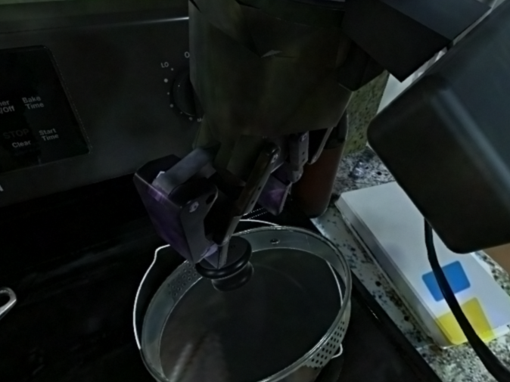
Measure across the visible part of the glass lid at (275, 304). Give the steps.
Real span ≈ 19.0 cm
Endpoints: (151, 374), (348, 265)
Span in pixels = √((348 - 151)² + (374 - 265)²) = 225 px
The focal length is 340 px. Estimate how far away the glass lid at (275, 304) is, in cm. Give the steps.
Depth = focal length × real span / span in pixels = 340 × 19.0 / 225 = 28.7 cm
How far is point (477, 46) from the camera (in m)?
0.08
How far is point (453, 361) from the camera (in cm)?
48.7
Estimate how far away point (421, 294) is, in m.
0.47
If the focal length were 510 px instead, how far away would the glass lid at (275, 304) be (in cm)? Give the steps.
Depth = focal length × real span / span in pixels = 510 × 19.0 / 225 = 43.1 cm
